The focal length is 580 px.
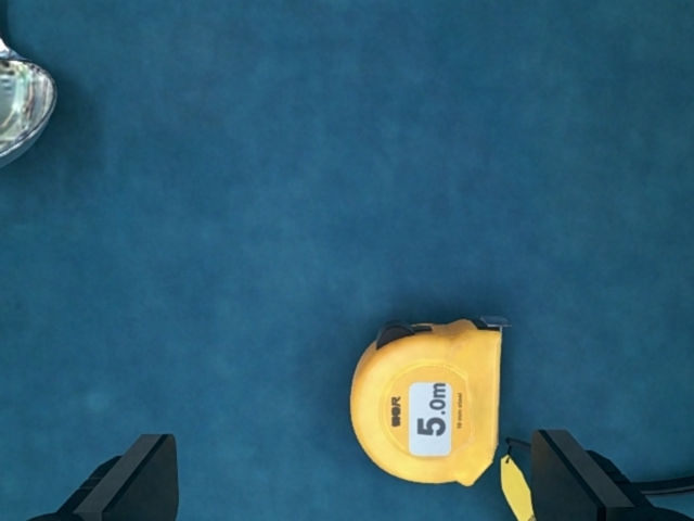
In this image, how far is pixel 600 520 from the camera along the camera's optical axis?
102mm

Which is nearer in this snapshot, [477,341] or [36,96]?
[477,341]

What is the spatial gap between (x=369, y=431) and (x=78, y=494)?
137 mm

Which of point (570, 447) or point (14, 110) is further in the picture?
point (14, 110)

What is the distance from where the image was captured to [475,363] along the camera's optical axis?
23.2cm

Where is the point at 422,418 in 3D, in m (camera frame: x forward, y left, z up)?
(0.235, -0.030, -0.064)

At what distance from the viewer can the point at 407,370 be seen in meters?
0.234

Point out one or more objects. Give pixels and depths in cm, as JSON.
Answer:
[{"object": "yellow tape measure", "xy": [418, 385], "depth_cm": 23.4}]

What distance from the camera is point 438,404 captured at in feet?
0.769

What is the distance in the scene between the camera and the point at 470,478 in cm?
23.7

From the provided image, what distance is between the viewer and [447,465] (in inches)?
9.30

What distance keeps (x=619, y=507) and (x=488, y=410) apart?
0.134 m

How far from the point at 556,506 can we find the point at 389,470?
0.408 feet

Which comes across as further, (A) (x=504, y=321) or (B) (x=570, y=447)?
(A) (x=504, y=321)

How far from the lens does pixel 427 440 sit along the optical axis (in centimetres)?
23.6

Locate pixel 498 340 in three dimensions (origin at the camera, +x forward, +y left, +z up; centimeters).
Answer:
(23.2, -6.0, -3.2)

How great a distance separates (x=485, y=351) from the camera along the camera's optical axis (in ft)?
0.758
